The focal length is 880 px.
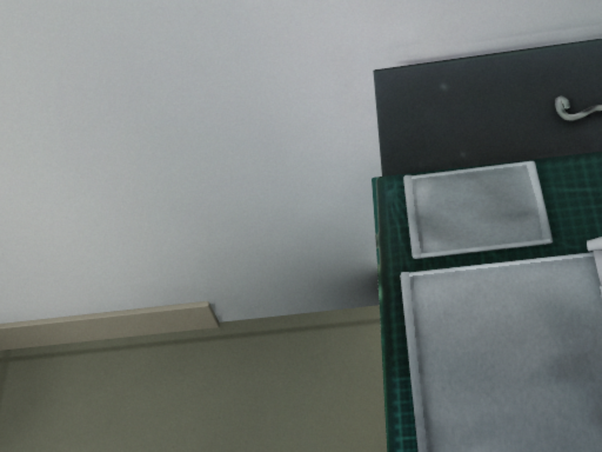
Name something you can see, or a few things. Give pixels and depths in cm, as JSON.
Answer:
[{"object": "green cutting mat", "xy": [570, 210], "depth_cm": 77.6}, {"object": "thin curly scrap", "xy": [561, 100], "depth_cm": 84.1}]

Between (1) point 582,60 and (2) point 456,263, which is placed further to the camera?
(1) point 582,60

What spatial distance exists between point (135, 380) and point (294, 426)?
12.42 inches

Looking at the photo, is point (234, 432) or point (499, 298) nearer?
point (499, 298)

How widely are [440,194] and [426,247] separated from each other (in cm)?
5.9

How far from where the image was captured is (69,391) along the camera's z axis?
1.624m

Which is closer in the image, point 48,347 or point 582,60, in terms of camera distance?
point 582,60

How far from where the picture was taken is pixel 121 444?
1.543m

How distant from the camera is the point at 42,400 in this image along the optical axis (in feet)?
5.322

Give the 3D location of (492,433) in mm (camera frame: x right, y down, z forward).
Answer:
(145, 157, 669)

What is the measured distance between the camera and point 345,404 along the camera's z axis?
151.4 centimetres

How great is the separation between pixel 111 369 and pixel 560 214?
3.524 feet

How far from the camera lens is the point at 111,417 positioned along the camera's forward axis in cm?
157.8

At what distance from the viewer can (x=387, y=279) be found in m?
0.767

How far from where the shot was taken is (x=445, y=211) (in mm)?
796

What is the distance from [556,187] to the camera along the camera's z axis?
2.598 feet

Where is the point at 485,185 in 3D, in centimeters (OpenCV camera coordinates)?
(16.8, -3.7, 80.5)

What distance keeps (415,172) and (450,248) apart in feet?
0.317
